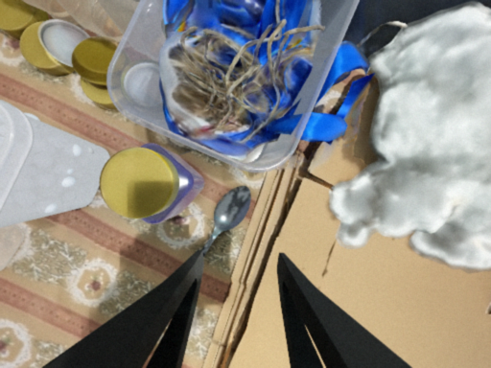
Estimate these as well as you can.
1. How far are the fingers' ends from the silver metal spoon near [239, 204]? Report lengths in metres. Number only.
0.117
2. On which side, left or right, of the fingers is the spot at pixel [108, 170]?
left
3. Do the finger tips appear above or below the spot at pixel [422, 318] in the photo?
Above
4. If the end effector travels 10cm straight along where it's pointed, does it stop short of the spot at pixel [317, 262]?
Nope
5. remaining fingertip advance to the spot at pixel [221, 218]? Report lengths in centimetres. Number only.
10.7
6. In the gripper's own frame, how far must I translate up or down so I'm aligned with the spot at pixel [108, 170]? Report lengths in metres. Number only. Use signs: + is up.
0.043
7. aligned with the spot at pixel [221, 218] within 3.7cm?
Nope
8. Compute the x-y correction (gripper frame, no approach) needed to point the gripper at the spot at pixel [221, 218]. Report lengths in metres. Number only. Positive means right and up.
[-0.030, -0.042]
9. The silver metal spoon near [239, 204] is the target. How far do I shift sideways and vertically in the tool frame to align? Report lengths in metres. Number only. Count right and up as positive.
[-0.006, -0.026]
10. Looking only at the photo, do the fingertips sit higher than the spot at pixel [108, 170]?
Nope
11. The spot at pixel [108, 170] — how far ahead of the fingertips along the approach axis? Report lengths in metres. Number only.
0.047
